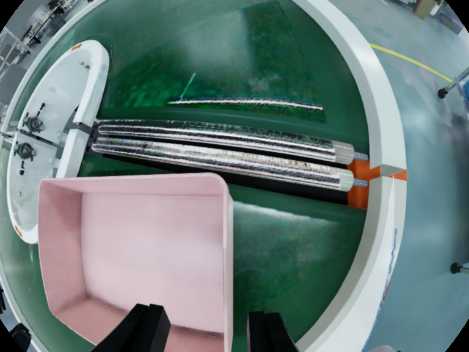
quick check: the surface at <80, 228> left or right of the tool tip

Left.

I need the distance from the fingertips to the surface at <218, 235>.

15.1 centimetres.

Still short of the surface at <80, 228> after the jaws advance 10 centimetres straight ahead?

Yes.

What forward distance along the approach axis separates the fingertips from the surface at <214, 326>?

8.4 centimetres.

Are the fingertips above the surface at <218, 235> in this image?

No.

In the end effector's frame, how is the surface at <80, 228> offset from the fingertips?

Left: 27.5 centimetres, then down: 7.6 centimetres, then forward: 16.8 centimetres.

